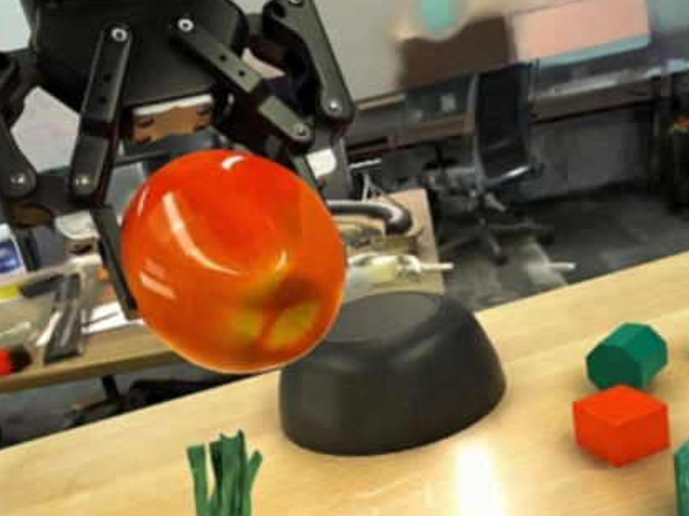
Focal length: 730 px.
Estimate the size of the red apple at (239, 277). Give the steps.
Actual span ~ 7.8 cm
Edge pixels: (198, 152), (270, 369)
Apparent span = sqrt((270 - 198)**2 + (369 - 152)**2) = 229 px
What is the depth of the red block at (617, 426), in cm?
39.9
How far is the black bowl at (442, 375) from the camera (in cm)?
50.7
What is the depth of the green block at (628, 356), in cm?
46.9
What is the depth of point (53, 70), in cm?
25.8
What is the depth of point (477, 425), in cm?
47.5
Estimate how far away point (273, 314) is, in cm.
22.8
